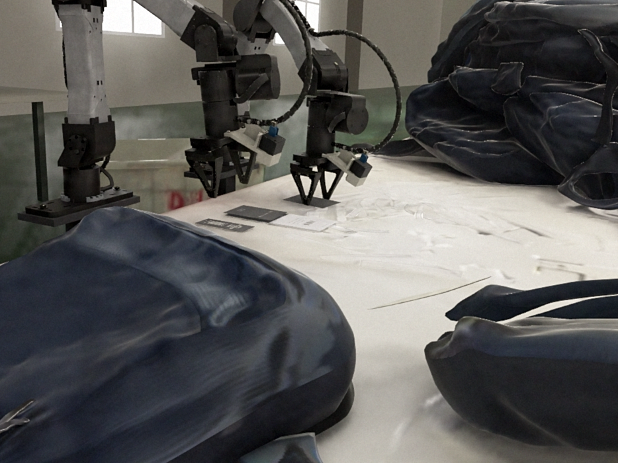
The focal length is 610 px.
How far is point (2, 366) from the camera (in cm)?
47.3
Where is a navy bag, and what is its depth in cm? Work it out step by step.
Position in the image: (529, 365)
Opposite edges: (573, 281), (573, 447)
Apparent size = 447 - 281 = 166 px
Actual size ≈ 11.0 cm
Distance from the camera = focal length · actual size / apparent size = 610 · 11.0 / 166 = 40.4 cm
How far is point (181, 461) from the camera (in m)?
0.36
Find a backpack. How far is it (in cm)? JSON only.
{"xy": [457, 138], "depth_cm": 152.8}
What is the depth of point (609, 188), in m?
1.31
